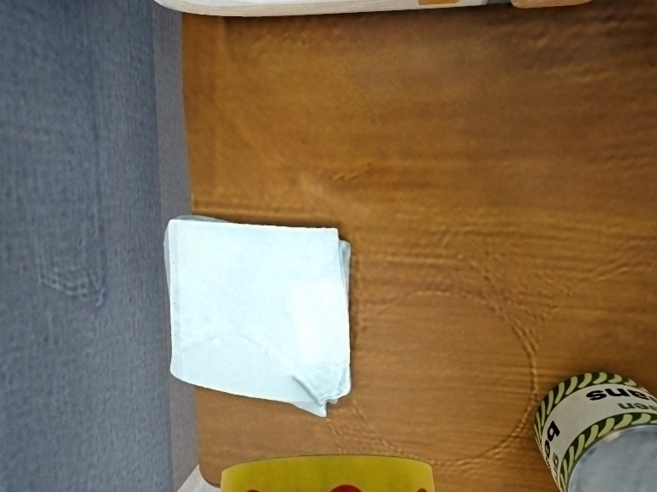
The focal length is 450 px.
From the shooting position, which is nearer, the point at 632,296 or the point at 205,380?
the point at 632,296

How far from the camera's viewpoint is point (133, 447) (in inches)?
14.82

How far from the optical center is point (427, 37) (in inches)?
9.43

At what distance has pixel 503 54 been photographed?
0.235 metres

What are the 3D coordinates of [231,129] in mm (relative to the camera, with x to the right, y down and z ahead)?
(-57, -68, 264)

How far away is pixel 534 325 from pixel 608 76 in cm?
13.5

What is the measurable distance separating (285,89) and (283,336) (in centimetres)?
14.3

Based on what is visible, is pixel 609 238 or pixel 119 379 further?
pixel 119 379

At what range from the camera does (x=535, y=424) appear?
257mm

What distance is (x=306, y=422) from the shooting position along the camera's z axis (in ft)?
0.927

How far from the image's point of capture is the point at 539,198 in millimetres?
242

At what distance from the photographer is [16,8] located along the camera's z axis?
0.257 metres

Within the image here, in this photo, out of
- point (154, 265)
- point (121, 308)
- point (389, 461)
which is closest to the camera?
point (389, 461)

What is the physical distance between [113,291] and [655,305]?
0.353 metres

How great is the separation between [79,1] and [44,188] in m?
0.128

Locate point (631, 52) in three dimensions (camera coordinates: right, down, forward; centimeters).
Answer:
(15.1, -9.6, 22.5)

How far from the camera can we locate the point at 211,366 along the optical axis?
0.279 m

